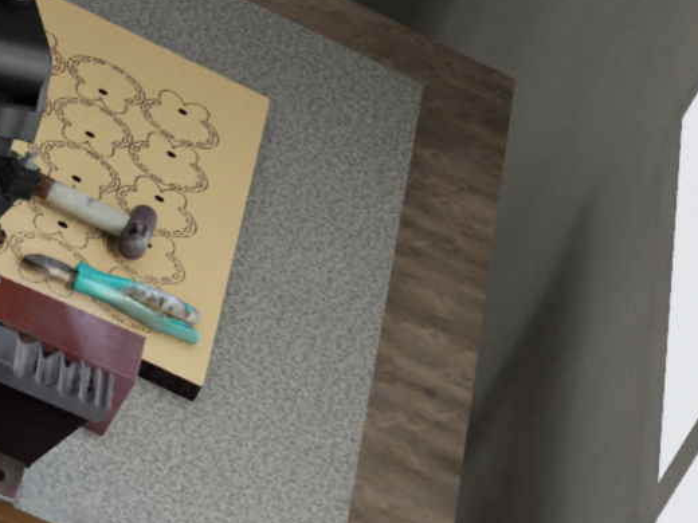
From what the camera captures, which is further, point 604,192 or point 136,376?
point 604,192

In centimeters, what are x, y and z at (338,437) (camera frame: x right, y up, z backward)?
(-0.9, -15.9, -451.3)

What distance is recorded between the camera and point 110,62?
4872mm

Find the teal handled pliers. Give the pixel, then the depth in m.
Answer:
(105,287), 4.467 m

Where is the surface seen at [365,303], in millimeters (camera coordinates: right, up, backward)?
(16, -40, -4747)

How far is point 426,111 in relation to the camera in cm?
522.2

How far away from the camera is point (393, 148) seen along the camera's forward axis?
5.048 meters

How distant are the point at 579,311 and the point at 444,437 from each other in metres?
0.485

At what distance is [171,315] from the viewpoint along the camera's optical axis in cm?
451.5

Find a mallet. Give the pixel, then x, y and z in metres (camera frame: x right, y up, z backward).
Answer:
(83, 207), at (-0.242, 0.050, -4.565)

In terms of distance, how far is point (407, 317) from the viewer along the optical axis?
4.829 m

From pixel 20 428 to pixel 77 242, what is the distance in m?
0.411

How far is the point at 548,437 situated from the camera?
4966 mm

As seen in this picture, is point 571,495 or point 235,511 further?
point 571,495

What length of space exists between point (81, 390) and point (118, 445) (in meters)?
0.193

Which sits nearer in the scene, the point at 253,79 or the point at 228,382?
the point at 228,382

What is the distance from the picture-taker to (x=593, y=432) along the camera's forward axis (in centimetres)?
476.6

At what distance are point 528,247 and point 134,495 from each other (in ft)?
4.517

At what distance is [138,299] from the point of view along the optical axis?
4.505 m
